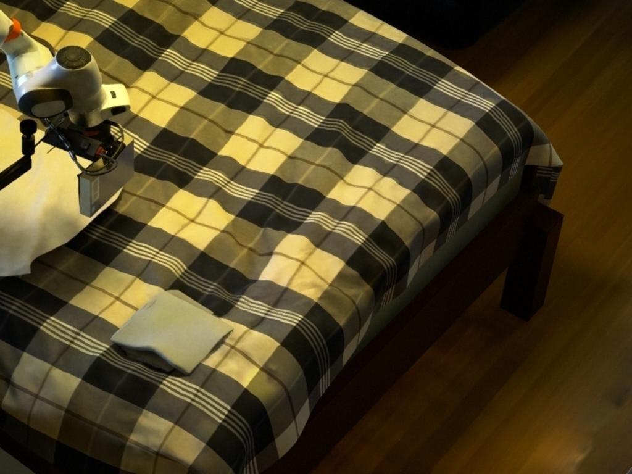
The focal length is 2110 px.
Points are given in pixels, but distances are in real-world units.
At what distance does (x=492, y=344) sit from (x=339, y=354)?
0.944 metres

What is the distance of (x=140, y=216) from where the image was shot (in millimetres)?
4733

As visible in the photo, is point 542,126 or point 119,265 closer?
point 119,265

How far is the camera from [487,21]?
19.702ft

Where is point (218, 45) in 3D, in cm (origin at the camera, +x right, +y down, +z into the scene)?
(-24.2, -47.3, 521.9)

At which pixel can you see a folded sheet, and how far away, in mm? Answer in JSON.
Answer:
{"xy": [165, 329], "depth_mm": 4432}

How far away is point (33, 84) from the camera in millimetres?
4287

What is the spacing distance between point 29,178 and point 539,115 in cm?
197.1

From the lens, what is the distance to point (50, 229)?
15.053ft

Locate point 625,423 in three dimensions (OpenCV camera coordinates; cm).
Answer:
(77.5, 46.8, 528.4)

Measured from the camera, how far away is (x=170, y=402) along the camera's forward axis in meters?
4.307

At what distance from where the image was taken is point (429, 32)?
5.996 metres

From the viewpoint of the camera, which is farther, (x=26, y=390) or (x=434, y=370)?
(x=434, y=370)

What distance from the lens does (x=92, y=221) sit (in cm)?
471.0

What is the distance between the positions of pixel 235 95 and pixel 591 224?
126.0 cm

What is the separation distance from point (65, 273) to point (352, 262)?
62.9cm

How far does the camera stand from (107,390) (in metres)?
4.332

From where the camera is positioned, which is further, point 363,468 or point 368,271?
point 363,468
